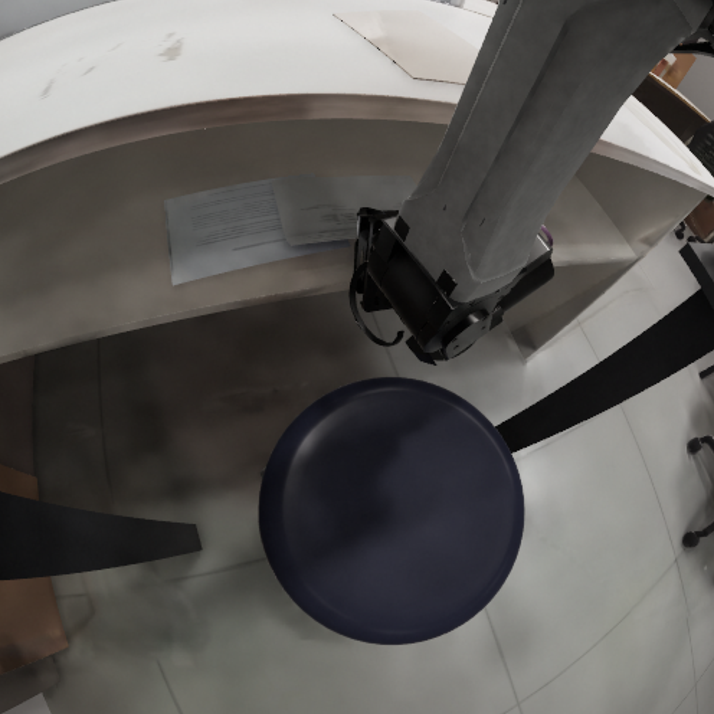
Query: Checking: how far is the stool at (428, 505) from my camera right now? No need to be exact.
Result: 38 centimeters
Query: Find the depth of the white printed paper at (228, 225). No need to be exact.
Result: 41 centimeters
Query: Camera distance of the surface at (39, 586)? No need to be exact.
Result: 47 centimeters
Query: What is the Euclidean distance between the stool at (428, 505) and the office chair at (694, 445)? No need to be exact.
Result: 130 centimeters
